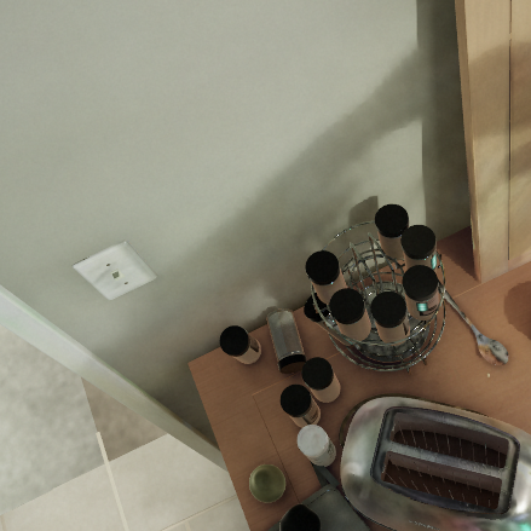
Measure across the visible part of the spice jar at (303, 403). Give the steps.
Physical size ≈ 4.2 cm
Edges: (287, 414), (313, 398)
Apparent size = √((313 − 287)² + (414 − 398)²) = 31 px
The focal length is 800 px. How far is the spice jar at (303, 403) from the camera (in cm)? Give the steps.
Depth = focal length × physical size ÷ apparent size = 800 × 4.2 ÷ 31 = 108.4 cm
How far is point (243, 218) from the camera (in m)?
1.00
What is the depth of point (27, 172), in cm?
76.9
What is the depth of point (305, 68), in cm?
80.5
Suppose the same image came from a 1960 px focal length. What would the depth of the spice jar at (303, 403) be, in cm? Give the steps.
Depth = focal length × physical size ÷ apparent size = 1960 × 4.2 ÷ 31 = 265.5 cm
